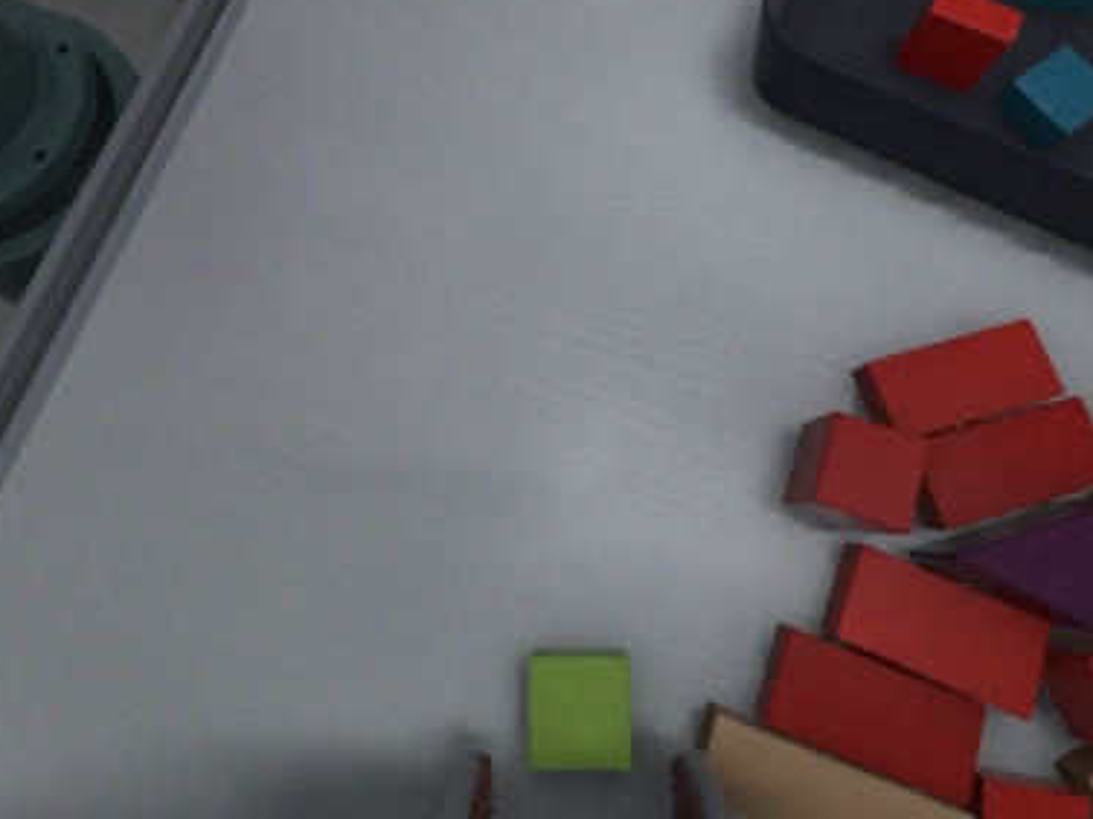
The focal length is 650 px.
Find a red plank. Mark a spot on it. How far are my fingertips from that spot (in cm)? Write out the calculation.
Where the fingertips would meet: pixel (582, 786), depth ~ 17.0 cm
Red plank: pixel (890, 596), depth ~ 19.6 cm
Forward = object depth - fingertip depth = 19.6 - 17.0 = 2.6 cm
Right of the fingertips ~ 9.4 cm
Down from the fingertips ~ -3.9 cm
Total distance = sqrt(forward**2 + right**2 + down**2) = sqrt(2.6**2 + 9.4**2 + (-3.9)**2) = 10.5 cm
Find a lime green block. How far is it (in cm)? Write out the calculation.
Location: (562, 683)
Edge pixels: (529, 708), (630, 708)
Span in pixels = 630 - 529 = 101 px
Actual span ~ 2.9 cm
Depth = focal length * actual span / span in pixels = 650 * 2.9 / 101 = 18.7 cm
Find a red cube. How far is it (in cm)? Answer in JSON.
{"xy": [844, 466], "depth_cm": 19.2}
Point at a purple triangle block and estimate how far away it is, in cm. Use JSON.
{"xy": [1042, 547], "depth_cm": 18.5}
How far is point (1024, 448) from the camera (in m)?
0.208
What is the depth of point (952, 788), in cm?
18.4
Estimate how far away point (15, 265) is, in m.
0.327
